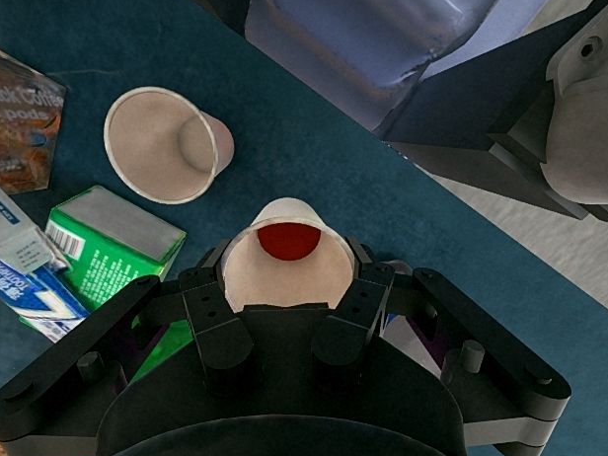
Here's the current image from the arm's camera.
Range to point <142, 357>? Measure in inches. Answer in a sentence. Relative to the camera, point <142, 357> sits at a depth of 3.6 inches.
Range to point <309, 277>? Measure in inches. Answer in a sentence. Relative to the camera, point <309, 277> sits at a depth of 7.1 inches.
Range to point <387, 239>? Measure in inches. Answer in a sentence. Relative to the camera, point <387, 239> sits at a depth of 10.8 inches.
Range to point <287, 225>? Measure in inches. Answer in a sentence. Relative to the camera, point <287, 225> sits at a depth of 7.7 inches.
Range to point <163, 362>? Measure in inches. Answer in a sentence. Relative to the camera, point <163, 362> sits at a depth of 2.6 inches.
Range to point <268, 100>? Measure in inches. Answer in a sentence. Relative to the camera, point <268, 100> sits at a depth of 8.7 inches.
